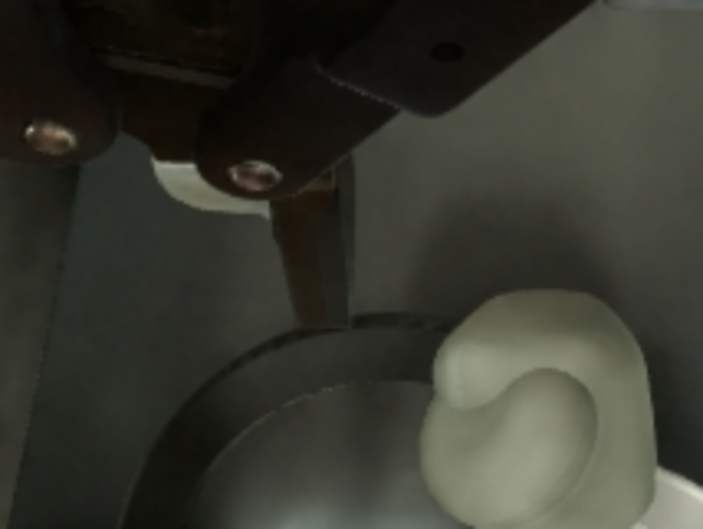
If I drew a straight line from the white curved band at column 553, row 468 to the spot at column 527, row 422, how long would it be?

8 mm

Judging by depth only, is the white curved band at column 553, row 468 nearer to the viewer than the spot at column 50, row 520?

Yes

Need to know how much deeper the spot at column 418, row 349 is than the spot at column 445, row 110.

139 mm

